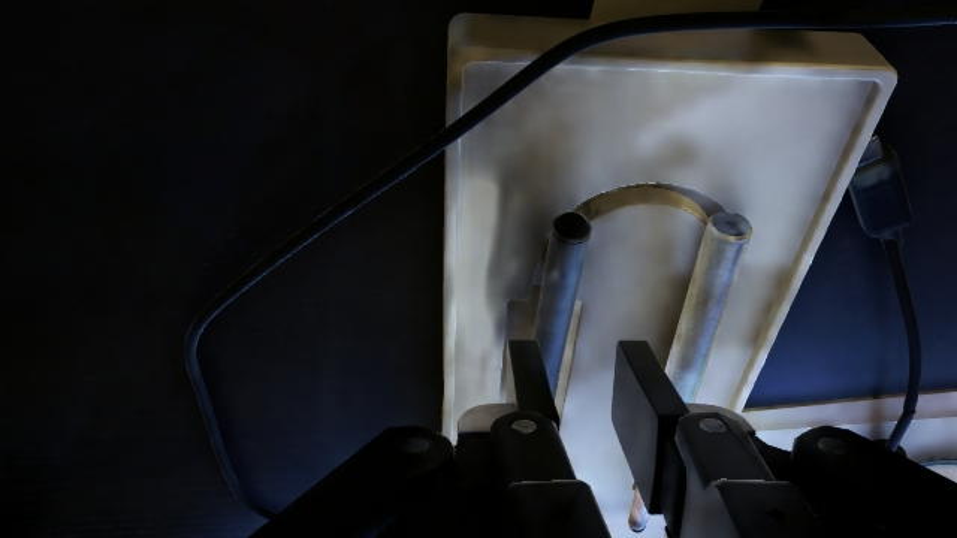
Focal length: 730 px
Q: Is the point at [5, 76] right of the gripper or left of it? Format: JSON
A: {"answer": "left"}
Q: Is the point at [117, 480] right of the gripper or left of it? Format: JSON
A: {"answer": "left"}
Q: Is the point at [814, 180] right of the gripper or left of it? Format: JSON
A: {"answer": "right"}
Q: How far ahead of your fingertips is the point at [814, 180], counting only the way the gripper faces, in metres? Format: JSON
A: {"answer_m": 0.010}
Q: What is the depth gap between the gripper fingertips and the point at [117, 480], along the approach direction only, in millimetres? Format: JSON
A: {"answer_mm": 89}
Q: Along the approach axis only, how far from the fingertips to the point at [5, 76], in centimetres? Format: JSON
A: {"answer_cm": 1.9}
